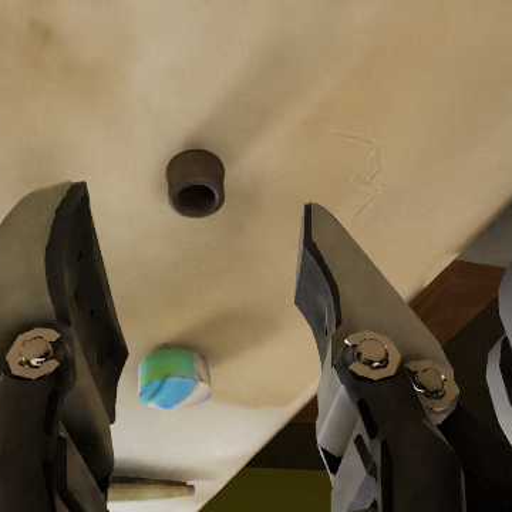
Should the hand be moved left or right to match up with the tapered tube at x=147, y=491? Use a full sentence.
To bring the tool in line with the tapered tube at x=147, y=491, nudge it left.
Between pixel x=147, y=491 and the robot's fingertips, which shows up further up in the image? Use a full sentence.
The robot's fingertips are further up in the image.
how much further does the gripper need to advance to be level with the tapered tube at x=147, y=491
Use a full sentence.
The gripper's remaining advance to be level with the tapered tube at x=147, y=491 is 0.011 m.
